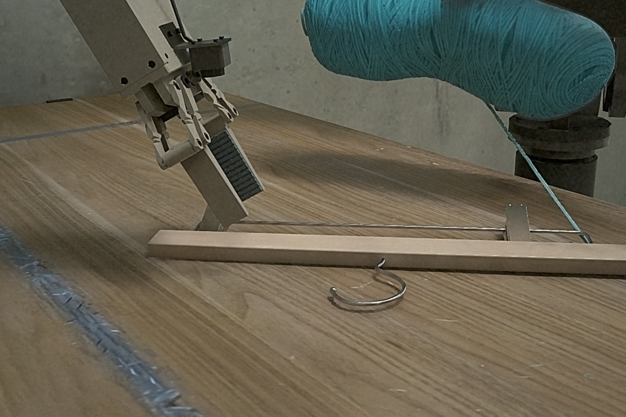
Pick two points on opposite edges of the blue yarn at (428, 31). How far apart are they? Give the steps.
Physical size ≈ 28.3 cm
Opposite edges: (305, 2), (614, 75)
Apparent size = √((614 − 305)² + (75 − 2)²) = 318 px
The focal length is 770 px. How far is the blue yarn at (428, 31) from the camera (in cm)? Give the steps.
Depth = focal length × physical size / apparent size = 770 × 28.3 / 318 = 68.5 cm
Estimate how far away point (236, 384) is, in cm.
41.7
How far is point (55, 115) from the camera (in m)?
1.103
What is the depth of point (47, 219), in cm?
67.6
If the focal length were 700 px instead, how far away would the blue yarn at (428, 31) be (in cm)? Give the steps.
Depth = focal length × physical size / apparent size = 700 × 28.3 / 318 = 62.3 cm
